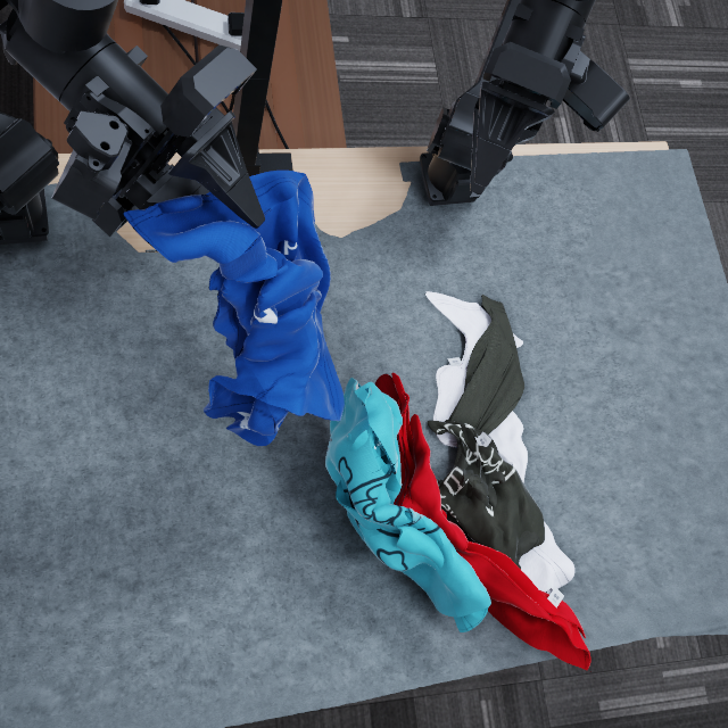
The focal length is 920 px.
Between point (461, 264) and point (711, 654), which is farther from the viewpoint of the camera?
point (711, 654)

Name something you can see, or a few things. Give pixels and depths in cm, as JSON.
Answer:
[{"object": "turquoise shirt", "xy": [367, 460], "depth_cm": 84.9}, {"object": "blue shirt", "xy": [294, 269], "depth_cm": 69.5}, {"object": "dark olive green shirt", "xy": [493, 393], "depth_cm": 104.5}, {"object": "white shirt", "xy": [446, 380], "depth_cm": 104.7}]

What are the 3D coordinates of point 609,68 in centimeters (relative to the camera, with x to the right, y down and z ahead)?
(59.8, -72.0, 225.2)

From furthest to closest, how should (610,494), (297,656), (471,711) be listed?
(471,711)
(610,494)
(297,656)

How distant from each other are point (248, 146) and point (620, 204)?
487 mm

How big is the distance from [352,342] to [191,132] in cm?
48.2

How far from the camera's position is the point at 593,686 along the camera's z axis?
1.742 metres

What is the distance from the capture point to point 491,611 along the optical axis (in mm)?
968

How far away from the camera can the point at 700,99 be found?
2277mm

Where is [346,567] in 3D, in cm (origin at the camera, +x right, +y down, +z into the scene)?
(-1.8, 21.1, 95.9)

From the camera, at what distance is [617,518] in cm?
103.7

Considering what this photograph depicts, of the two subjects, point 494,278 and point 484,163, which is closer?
point 484,163

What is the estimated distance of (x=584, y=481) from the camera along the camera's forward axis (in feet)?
3.424

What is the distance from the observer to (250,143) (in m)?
1.009

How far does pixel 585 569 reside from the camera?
1010 mm

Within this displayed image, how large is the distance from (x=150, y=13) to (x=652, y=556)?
4.077 ft

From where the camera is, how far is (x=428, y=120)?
2096mm

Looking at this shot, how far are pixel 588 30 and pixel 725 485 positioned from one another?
5.080ft
